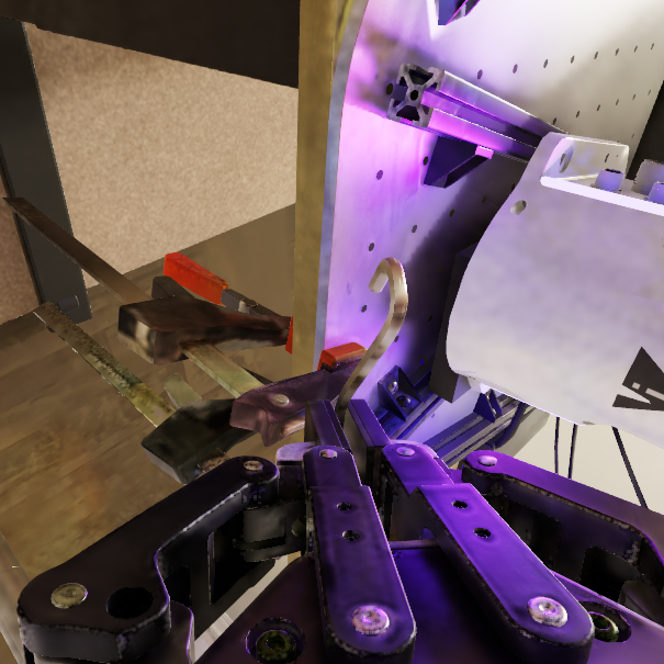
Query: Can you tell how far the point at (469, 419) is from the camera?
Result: 55.5 cm
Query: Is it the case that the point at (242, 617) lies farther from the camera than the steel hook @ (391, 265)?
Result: No
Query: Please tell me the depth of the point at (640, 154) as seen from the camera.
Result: 60.1 cm
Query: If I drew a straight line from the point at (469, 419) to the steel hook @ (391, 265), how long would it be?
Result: 46.9 cm
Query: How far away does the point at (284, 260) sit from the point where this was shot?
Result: 136.2 cm
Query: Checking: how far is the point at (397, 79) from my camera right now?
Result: 26.0 cm
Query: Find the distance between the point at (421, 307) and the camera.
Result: 38.2 cm
